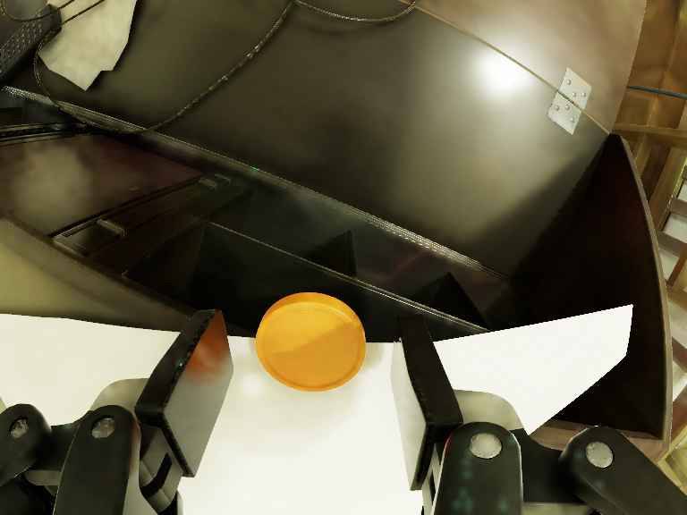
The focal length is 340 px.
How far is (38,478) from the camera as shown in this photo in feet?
0.112

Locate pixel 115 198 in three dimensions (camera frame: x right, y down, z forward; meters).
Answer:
(-0.149, -0.038, 0.188)

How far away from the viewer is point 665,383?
16.9cm

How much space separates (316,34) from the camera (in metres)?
0.287

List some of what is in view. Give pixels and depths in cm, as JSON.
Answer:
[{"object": "orange disc", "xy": [292, 340], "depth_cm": 9.3}]

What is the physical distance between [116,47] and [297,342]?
39.9cm

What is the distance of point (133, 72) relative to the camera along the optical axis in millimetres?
292

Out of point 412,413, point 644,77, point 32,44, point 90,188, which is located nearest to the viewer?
point 412,413

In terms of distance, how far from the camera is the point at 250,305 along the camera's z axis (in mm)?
234

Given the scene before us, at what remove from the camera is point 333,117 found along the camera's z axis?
0.317 metres

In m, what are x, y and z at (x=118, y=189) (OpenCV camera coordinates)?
(-0.158, -0.047, 0.202)

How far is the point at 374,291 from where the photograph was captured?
0.231 m

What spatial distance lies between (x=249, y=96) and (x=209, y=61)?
0.060 m

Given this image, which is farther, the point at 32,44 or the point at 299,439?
the point at 32,44

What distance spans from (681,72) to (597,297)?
3.789 ft

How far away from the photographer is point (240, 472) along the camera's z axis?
0.124 meters

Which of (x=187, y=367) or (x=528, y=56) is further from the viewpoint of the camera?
(x=528, y=56)

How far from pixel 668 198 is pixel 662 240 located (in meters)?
0.119
